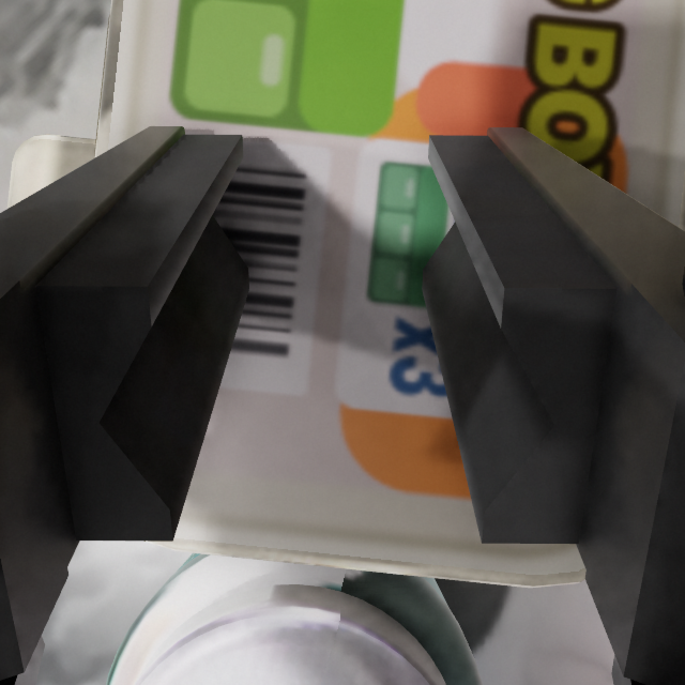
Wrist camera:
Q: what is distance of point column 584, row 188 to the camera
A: 3.0 inches
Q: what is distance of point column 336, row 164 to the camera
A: 4.6 inches
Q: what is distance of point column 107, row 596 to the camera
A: 8.1 inches
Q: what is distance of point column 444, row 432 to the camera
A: 4.5 inches
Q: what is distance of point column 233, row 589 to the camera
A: 5.1 inches
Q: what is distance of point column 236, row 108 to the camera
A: 4.6 inches
